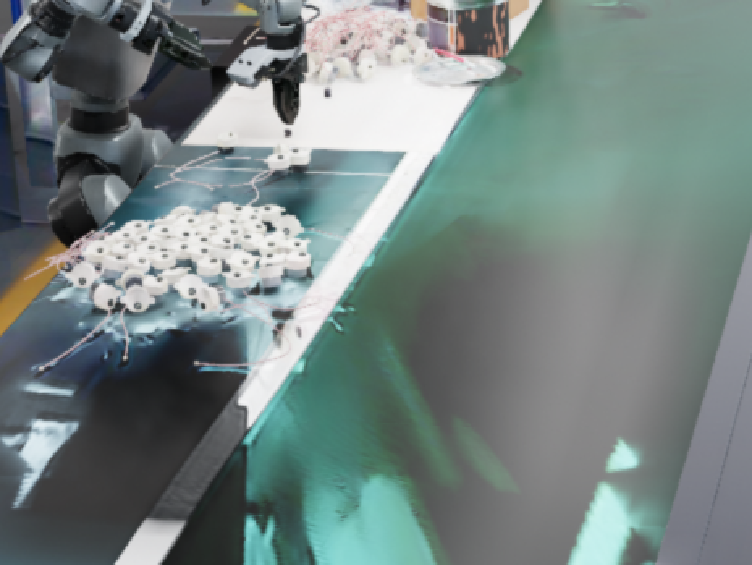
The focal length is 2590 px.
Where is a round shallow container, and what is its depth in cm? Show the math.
Location: (445, 68)
Edges: (414, 76), (505, 67)
Size in the image = sqrt((505 - 414)^2 + (76 - 67)^2) = 91 px
Actual size ≈ 14.3 cm
Depth = focal length * actual size / size in the image = 2590 * 14.3 / 91 = 407.0 cm
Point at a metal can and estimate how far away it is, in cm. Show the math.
Location: (460, 4)
Edges: (427, 16), (509, 16)
Size in the image = 509 - 427 = 82 px
Actual size ≈ 12.8 cm
Depth = focal length * actual size / size in the image = 2590 * 12.8 / 82 = 404.3 cm
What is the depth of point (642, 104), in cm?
380.7
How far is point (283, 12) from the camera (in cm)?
365.6
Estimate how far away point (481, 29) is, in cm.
401.3
